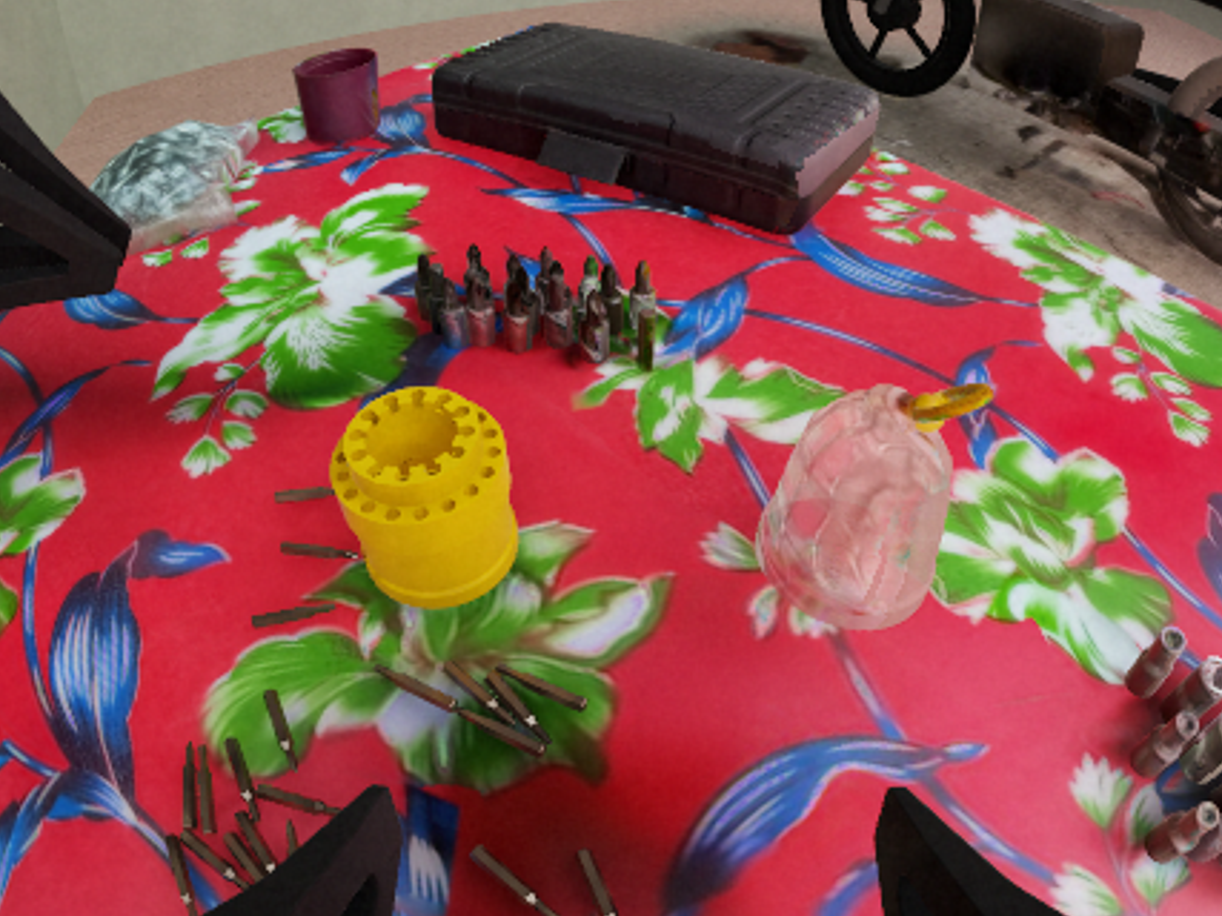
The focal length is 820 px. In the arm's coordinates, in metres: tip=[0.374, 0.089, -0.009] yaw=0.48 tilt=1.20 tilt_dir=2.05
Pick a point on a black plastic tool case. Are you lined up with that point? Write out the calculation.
Black plastic tool case: pixel (808, 144)
Where the gripper would land if lowered vertically: (638, 909)
Gap right in the image ≈ 0.080 m
Gap up in the image ≈ 0.309 m
Image right, in the arm's axes = (cos(yaw), sin(yaw)) = (cos(0.48), sin(0.48)) = (0.887, 0.462)
Image up, in the arm's axes = (-sin(yaw), cos(yaw)) = (-0.462, 0.887)
Move = gap right * image right + gap up * image up = 0.080 * (0.887, 0.462) + 0.309 * (-0.462, 0.887) = (-0.072, 0.311) m
New position = tip + move = (0.374, 0.089) + (-0.072, 0.311) = (0.302, 0.400) m
Distance to move = sqrt((-0.072)^2 + 0.311^2) = 0.319 m
Lined up (within 0.02 m)? 0.319 >= 0.02, so no
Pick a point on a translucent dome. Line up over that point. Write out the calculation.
Translucent dome: pixel (880, 447)
Where the gripper would land if lowered vertically: (638, 909)
Gap right in the image ≈ 0.062 m
Gap up in the image ≈ 0.097 m
Image right, in the arm's axes = (cos(yaw), sin(yaw)) = (cos(0.48), sin(0.48)) = (0.887, 0.462)
Image up, in the arm's axes = (-sin(yaw), cos(yaw)) = (-0.462, 0.887)
Move = gap right * image right + gap up * image up = 0.062 * (0.887, 0.462) + 0.097 * (-0.462, 0.887) = (0.010, 0.115) m
New position = tip + move = (0.374, 0.089) + (0.010, 0.115) = (0.384, 0.204) m
Distance to move = sqrt(0.010^2 + 0.115^2) = 0.115 m
Lined up before the move (within 0.02 m)? 0.115 >= 0.02, so no
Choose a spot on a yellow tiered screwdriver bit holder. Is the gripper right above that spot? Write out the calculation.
Yellow tiered screwdriver bit holder: pixel (433, 516)
Where the gripper would land if lowered vertically: (638, 909)
Gap right in the image ≈ -0.052 m
Gap up in the image ≈ 0.088 m
Image right, in the arm's axes = (cos(yaw), sin(yaw)) = (cos(0.48), sin(0.48)) = (0.887, 0.462)
Image up, in the arm's axes = (-sin(yaw), cos(yaw)) = (-0.462, 0.887)
Move = gap right * image right + gap up * image up = -0.052 * (0.887, 0.462) + 0.088 * (-0.462, 0.887) = (-0.087, 0.054) m
New position = tip + move = (0.374, 0.089) + (-0.087, 0.054) = (0.287, 0.143) m
Distance to move = sqrt((-0.087)^2 + 0.054^2) = 0.102 m
Lined up (within 0.02 m)? 0.102 >= 0.02, so no
